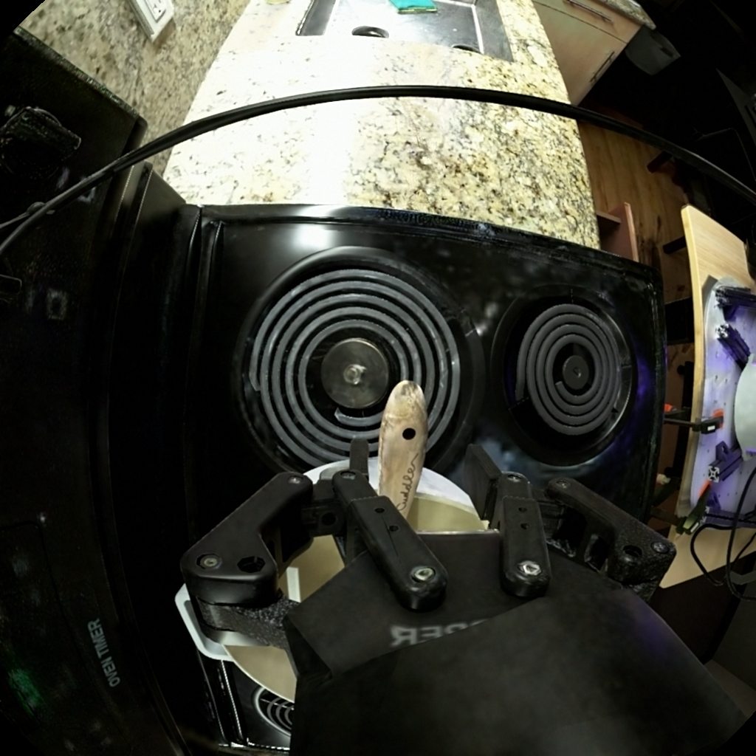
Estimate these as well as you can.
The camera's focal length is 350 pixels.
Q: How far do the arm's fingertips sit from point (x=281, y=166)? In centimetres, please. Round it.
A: 39 centimetres.
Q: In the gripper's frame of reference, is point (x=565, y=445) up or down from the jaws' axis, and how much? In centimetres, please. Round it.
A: Down 7 centimetres.
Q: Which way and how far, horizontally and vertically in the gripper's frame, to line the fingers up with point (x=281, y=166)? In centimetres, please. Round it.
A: Left 13 centimetres, up 26 centimetres.
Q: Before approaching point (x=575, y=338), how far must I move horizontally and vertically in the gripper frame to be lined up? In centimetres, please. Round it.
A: Right 19 centimetres, up 5 centimetres.
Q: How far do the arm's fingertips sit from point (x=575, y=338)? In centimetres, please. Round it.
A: 25 centimetres.
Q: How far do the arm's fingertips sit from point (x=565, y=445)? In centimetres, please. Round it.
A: 25 centimetres.
